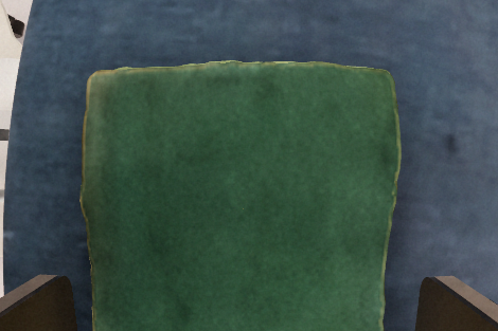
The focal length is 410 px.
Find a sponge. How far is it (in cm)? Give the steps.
Location: (286, 230)
Edges: (91, 267), (384, 271)
Apparent span = √((384 - 91)² + (271 - 267)²) = 293 px
True span ≈ 6.4 cm
Distance = focal length × true span / apparent span = 410 × 6.4 / 293 = 9.0 cm
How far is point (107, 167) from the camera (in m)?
0.082
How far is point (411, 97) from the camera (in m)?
0.108
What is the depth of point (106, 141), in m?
0.081
